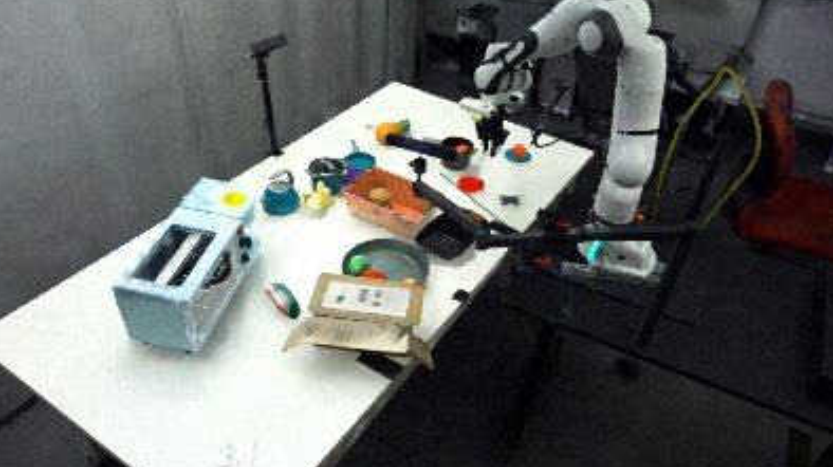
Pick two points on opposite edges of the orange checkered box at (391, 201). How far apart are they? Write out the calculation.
Physical span ≈ 27.2 cm
Edge pixels: (350, 185), (431, 218)
Apparent span = sqrt((431 - 350)^2 + (218 - 185)^2) = 87 px
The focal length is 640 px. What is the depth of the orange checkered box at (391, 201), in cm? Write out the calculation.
Distance from the camera = focal length * physical span / apparent span = 640 * 27.2 / 87 = 200.1 cm
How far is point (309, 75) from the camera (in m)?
3.116
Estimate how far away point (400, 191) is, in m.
2.042
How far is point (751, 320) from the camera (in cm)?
176.0
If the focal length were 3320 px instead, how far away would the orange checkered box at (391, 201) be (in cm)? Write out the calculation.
Distance from the camera = focal length * physical span / apparent span = 3320 * 27.2 / 87 = 1038.0 cm
